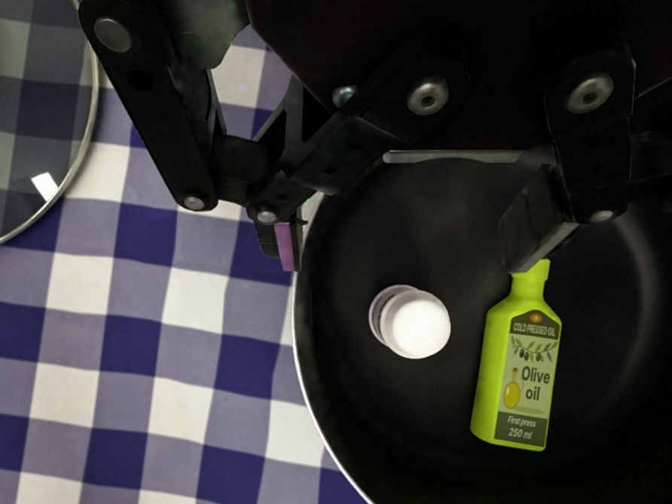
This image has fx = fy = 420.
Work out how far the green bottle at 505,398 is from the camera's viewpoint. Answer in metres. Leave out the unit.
0.262
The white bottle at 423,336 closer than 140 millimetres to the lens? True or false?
False.
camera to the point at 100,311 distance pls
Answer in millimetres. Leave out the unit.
295
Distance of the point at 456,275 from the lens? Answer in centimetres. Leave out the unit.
29.7
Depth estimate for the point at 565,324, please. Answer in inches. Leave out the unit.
11.6
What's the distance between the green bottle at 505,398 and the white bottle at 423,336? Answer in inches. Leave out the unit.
3.2
